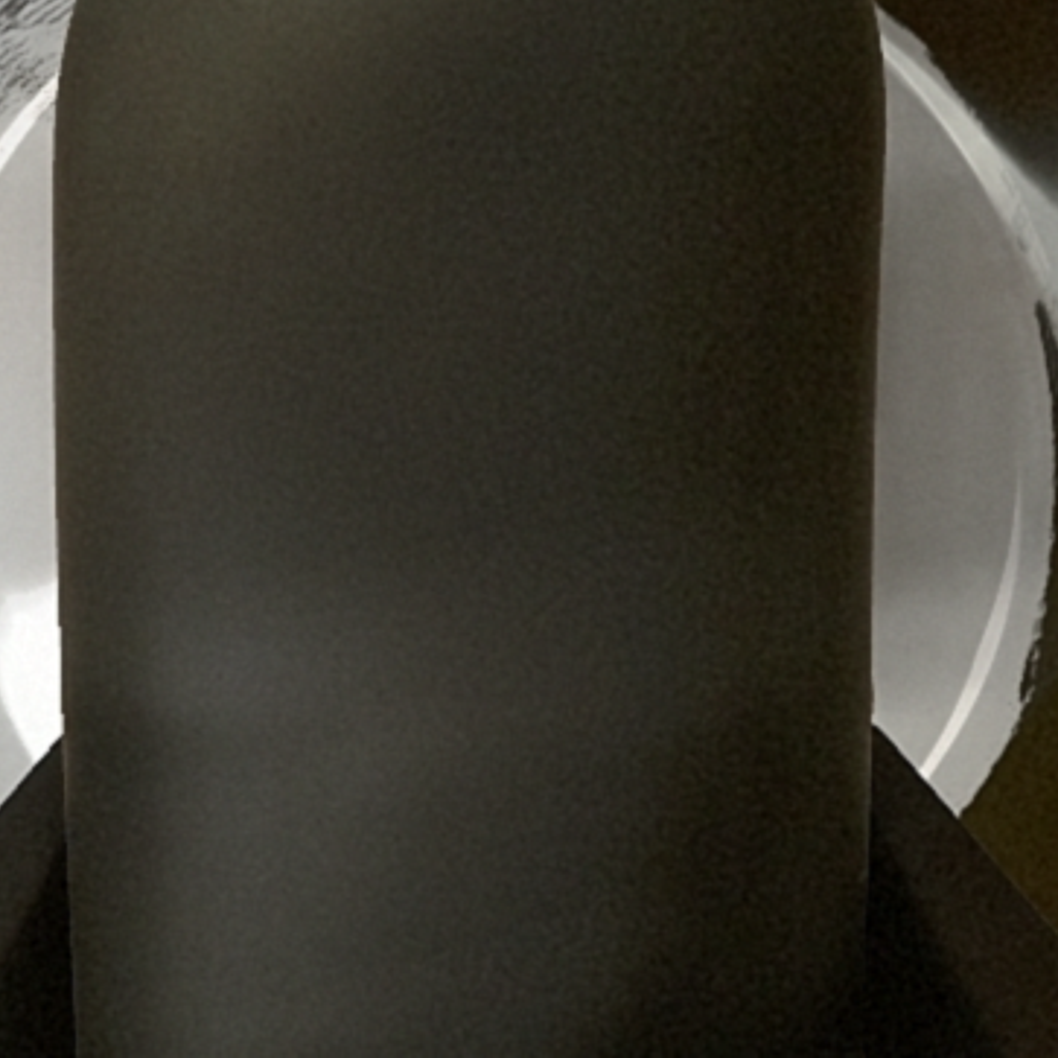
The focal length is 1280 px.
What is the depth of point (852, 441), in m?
0.093
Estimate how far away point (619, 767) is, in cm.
8.9
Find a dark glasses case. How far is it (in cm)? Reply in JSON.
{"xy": [482, 27], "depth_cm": 8.7}
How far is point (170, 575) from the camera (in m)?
0.089
